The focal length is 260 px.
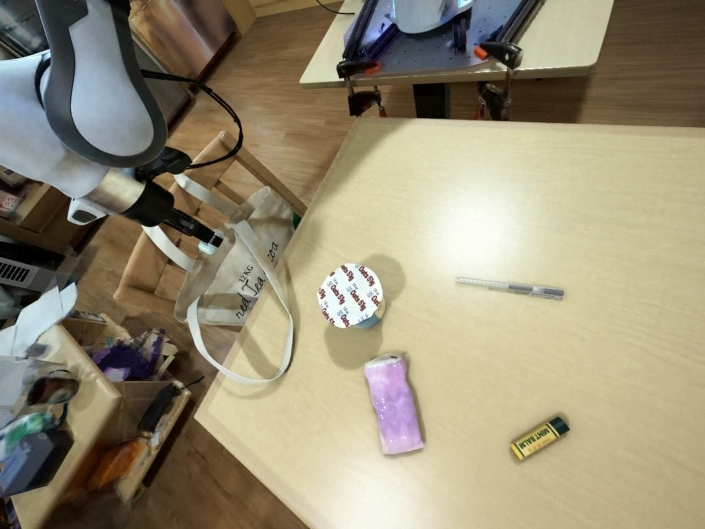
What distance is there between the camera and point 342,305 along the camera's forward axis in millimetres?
382

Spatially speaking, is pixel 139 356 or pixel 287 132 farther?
pixel 287 132

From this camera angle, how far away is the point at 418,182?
51.9cm

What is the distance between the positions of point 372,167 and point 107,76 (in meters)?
0.428

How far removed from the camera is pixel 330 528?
352 millimetres

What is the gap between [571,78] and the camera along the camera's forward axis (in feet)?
4.529

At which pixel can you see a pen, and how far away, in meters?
(543, 290), 0.366 meters

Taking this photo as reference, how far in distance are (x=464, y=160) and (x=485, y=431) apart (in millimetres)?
450

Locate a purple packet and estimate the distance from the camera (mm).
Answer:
(396,405), 363 mm

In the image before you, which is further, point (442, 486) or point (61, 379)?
point (61, 379)

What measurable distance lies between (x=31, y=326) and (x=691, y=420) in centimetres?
233.4

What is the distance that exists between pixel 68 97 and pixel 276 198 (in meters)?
0.390

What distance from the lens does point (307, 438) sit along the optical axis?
405mm

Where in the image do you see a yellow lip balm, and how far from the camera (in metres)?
(535,436), 0.308 metres

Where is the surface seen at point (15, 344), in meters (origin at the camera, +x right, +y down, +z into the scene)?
(-1.757, 0.415, 1.358)

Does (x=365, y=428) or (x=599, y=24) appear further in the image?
(x=599, y=24)

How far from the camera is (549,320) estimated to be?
0.360 m

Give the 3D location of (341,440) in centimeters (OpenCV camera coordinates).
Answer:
(-1.7, 26.3, 38.9)

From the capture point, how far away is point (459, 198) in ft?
1.563

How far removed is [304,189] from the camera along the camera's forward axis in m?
1.729
